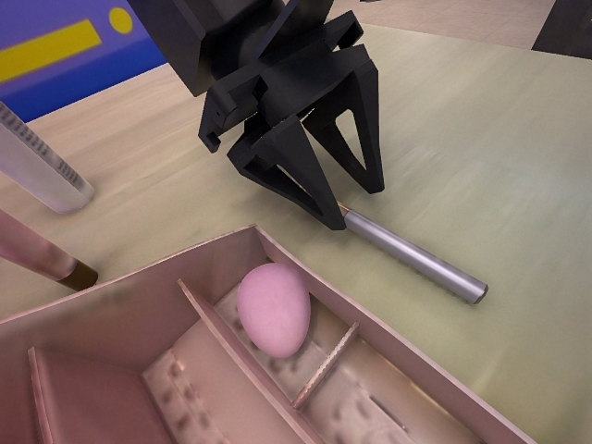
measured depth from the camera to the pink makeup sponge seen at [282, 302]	0.128 m
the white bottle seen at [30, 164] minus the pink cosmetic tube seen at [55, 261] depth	0.043 m
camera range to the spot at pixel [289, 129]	0.123 m
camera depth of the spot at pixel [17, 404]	0.105 m
